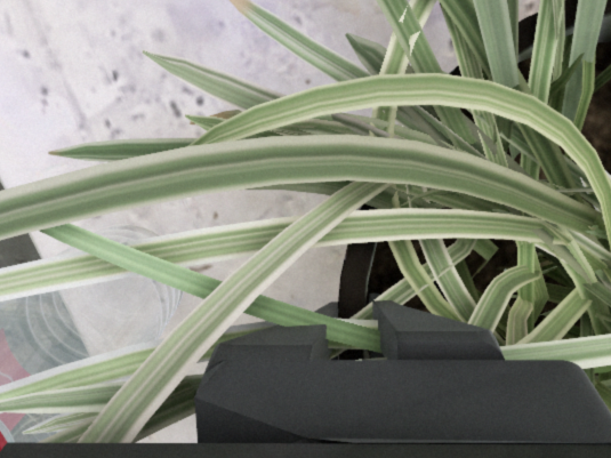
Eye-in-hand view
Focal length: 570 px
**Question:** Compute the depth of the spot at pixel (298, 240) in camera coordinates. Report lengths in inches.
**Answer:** 5.1 inches

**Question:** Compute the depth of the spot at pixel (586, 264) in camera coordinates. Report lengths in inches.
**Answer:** 6.1 inches

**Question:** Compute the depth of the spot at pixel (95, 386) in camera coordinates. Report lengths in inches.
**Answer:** 4.8 inches

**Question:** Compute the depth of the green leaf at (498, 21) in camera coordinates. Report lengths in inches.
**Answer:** 4.9 inches

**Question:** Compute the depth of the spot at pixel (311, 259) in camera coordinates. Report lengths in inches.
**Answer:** 13.3 inches

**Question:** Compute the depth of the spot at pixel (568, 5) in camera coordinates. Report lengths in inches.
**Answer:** 6.0 inches

